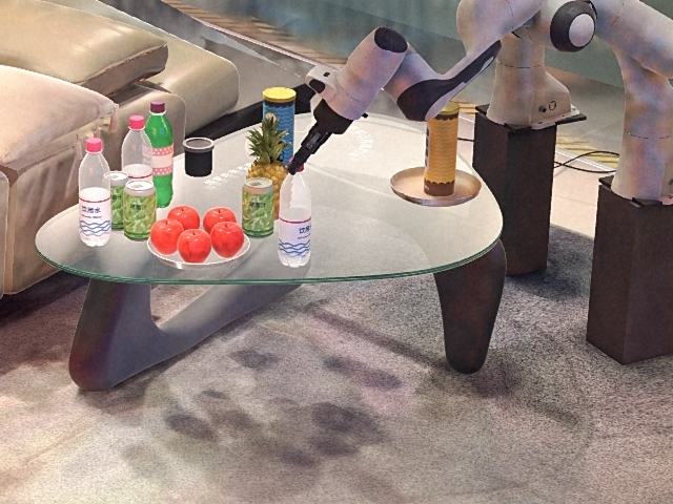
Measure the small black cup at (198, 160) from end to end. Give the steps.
Real size ≈ 9.1 cm
Edge pixels: (198, 137), (198, 177)
Size in pixels = 177 - 137 = 40 px
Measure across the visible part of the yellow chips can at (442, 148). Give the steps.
Real size ≈ 6.7 cm
Edge pixels: (425, 147), (457, 150)
Size in pixels = √((457 - 425)² + (150 - 147)²) = 32 px
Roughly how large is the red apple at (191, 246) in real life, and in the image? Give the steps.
Real size ≈ 7.0 cm
Edge pixels: (176, 246), (212, 246)
Size in pixels = 212 - 176 = 36 px
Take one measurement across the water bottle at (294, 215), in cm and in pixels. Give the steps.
Real size ≈ 6.4 cm
Edge pixels: (278, 215), (311, 216)
Size in pixels = √((311 - 278)² + (216 - 215)²) = 33 px
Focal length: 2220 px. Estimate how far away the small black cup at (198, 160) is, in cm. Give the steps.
Depth = focal length · real size / size in pixels = 2220 · 9.1 / 40 = 505.1 cm
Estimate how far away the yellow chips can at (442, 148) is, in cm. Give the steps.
Depth = focal length · real size / size in pixels = 2220 · 6.7 / 32 = 464.8 cm
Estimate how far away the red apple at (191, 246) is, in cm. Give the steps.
Depth = focal length · real size / size in pixels = 2220 · 7.0 / 36 = 431.7 cm
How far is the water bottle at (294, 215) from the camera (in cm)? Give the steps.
Depth = focal length · real size / size in pixels = 2220 · 6.4 / 33 = 430.5 cm
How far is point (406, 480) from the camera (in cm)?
443.4
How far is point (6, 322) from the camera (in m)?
5.00
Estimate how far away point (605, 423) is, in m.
4.68
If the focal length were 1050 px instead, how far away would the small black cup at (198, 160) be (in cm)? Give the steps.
Depth = focal length · real size / size in pixels = 1050 · 9.1 / 40 = 238.9 cm
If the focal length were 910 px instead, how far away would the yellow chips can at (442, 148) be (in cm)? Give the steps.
Depth = focal length · real size / size in pixels = 910 · 6.7 / 32 = 190.5 cm
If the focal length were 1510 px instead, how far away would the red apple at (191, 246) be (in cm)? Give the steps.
Depth = focal length · real size / size in pixels = 1510 · 7.0 / 36 = 293.6 cm
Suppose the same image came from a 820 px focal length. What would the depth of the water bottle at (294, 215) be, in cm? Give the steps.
Depth = focal length · real size / size in pixels = 820 · 6.4 / 33 = 159.0 cm
